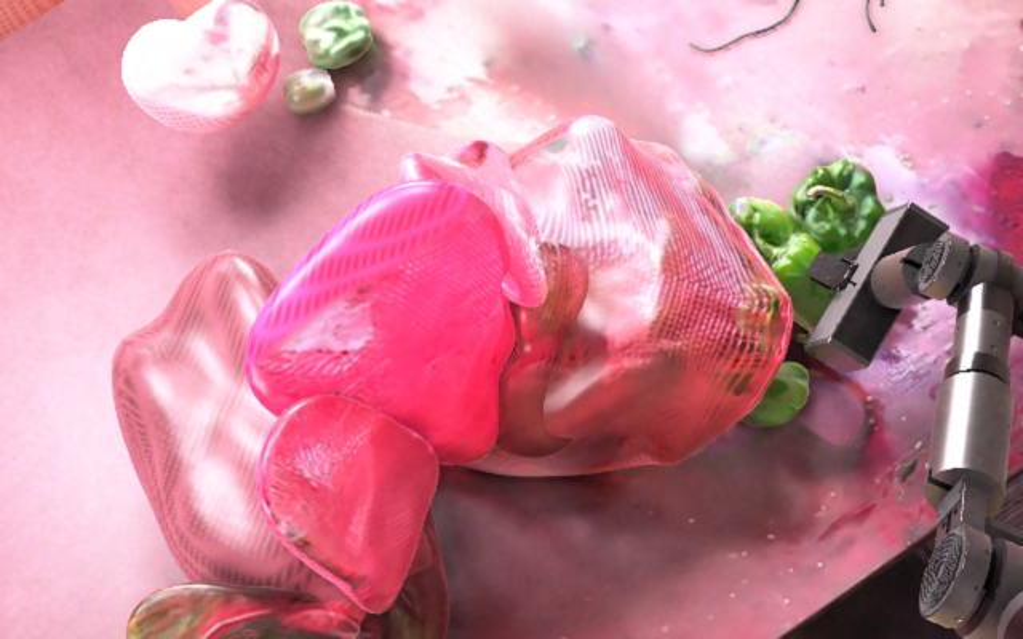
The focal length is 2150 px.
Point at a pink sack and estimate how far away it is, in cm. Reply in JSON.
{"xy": [322, 365], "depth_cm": 187.3}
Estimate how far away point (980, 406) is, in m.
1.653
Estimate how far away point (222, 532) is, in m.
1.892
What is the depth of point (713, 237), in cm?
198.3
